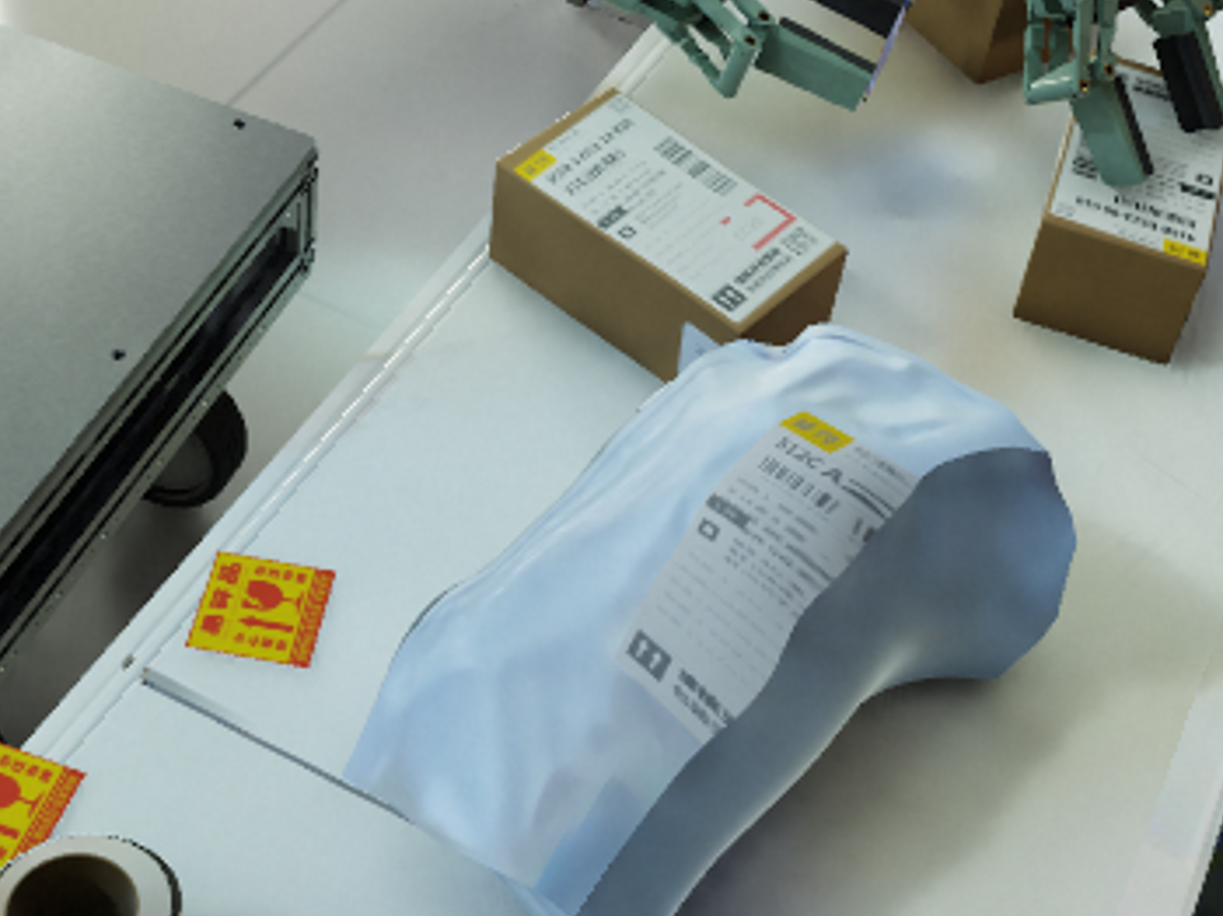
Find the true width of the pale blue plastic mailer bag. Measure in inches. 5.2in
Estimate the true distance between the yellow warning sticker seen at (5, 798) and the pale blue plastic mailer bag seen at (616, 739). Measure in inches. 9.3in
Which one's nearer, the pale blue plastic mailer bag or the brown box seen at (574, 218)? the pale blue plastic mailer bag
